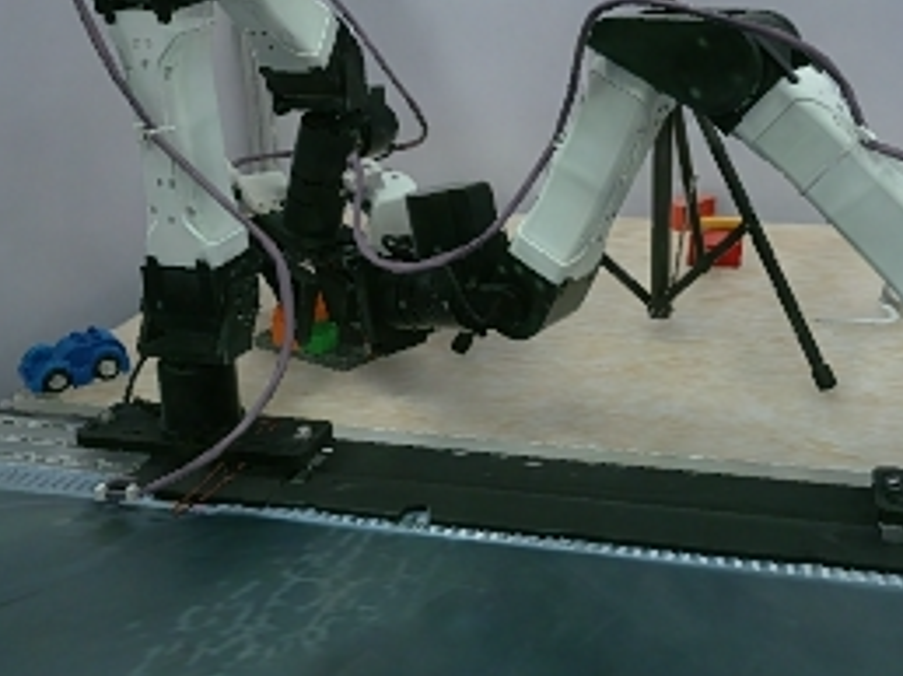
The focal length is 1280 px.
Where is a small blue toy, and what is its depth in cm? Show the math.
Position in the image: (106, 348)
Edges: (21, 381), (121, 345)
Span in the image = √((121 − 21)² + (381 − 345)²) = 106 px
Physical span ≈ 9.5 cm
Distance = focal length × physical span / span in the image = 1280 × 9.5 / 106 = 114.7 cm
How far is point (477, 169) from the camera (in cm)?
172.9
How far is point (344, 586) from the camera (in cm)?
83.0
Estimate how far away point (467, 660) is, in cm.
74.6
